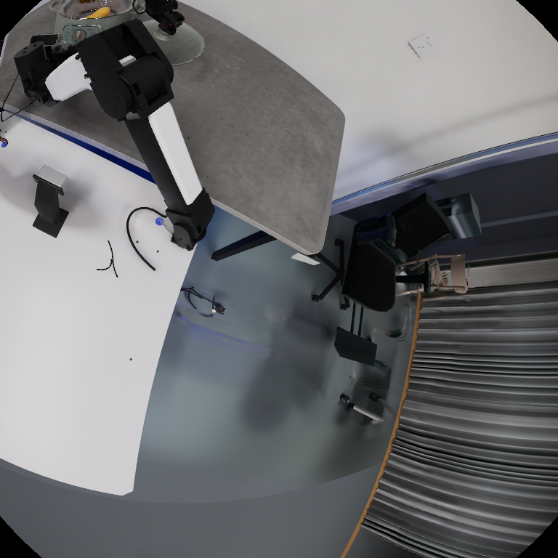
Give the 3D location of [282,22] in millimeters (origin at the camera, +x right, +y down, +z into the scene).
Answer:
(12, -978, 608)

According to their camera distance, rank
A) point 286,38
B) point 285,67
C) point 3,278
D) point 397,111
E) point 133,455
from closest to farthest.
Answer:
point 3,278 → point 133,455 → point 286,38 → point 285,67 → point 397,111

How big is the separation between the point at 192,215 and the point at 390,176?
1327 mm

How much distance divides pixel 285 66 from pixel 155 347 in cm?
111.6

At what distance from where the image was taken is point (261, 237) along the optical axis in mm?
926

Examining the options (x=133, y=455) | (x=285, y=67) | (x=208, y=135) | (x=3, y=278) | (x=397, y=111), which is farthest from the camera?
(x=397, y=111)

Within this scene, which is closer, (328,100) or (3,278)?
(3,278)

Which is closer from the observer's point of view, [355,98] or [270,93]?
[270,93]

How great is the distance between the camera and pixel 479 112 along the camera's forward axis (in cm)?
68.1

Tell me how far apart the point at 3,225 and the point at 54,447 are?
45.9 cm

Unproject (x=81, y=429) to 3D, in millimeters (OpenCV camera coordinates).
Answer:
(-397, 302, 333)

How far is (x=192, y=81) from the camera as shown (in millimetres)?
556

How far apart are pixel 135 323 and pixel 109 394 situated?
0.530 feet

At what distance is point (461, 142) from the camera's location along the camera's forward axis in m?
0.879

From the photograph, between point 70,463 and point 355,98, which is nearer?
point 70,463

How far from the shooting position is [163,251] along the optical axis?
502 mm

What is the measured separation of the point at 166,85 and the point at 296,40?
33.97 inches

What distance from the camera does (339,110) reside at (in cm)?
96.3

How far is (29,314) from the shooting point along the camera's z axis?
0.309 metres

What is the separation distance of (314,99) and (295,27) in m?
0.333

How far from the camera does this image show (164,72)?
21.1 cm

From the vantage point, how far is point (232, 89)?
63.6 cm

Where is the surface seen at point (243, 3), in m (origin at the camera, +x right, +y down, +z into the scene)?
(-0.136, -1.038, 0.534)
